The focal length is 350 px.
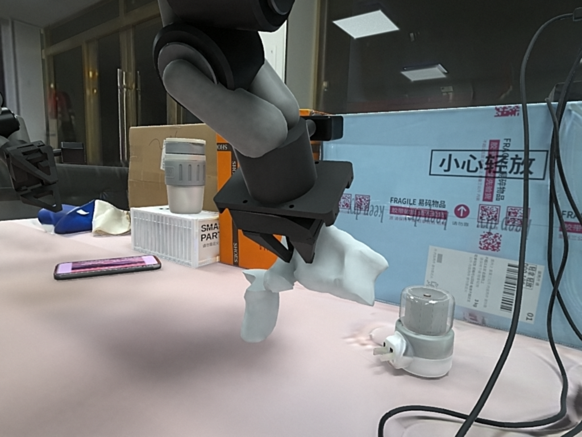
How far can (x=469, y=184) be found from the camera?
0.441 meters

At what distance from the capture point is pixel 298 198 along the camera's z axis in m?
0.261

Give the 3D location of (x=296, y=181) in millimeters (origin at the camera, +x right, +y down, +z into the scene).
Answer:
(4, -27, 253)

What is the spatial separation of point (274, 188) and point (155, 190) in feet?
2.377

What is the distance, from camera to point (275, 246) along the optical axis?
311 mm

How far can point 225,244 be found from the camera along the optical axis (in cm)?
68.0

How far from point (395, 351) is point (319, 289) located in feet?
0.313

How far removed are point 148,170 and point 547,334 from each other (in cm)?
87.0

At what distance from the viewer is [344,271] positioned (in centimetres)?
29.8

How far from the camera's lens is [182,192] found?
67.9cm

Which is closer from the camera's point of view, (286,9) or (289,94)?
(286,9)

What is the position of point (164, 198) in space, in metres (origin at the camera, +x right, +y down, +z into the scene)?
(-0.319, -0.051, 0.879)

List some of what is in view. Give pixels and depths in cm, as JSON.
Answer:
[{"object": "pale grey cloth", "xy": [337, 262], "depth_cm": 31.1}, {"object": "white ribbed storage box", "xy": [159, 236], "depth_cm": 71.0}, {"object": "thick black cable", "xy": [469, 420], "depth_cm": 22.6}]

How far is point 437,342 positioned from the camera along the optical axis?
0.322 m

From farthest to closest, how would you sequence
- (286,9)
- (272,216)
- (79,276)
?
(79,276) > (272,216) > (286,9)

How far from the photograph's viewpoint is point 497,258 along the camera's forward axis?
0.434 m

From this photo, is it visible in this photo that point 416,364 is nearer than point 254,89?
No

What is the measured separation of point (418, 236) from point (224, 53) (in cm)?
37.5
